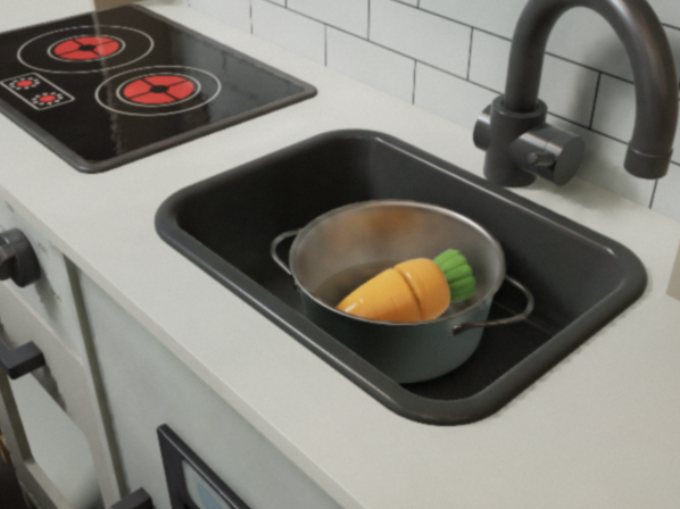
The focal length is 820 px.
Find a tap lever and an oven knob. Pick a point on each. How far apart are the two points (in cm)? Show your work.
Tap lever: pixel (554, 157), depth: about 46.9 cm
Oven knob: pixel (17, 258), depth: about 52.9 cm
Offset in the image plane: about 33.9 cm
Depth offset = 52.9 - 46.9 = 6.0 cm
Distance = sqrt(offset in the image plane^2 + depth offset^2) = sqrt(33.9^2 + 6.0^2) = 34.4 cm
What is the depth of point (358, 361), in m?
0.365
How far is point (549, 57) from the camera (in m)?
0.499
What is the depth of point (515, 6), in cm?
50.3
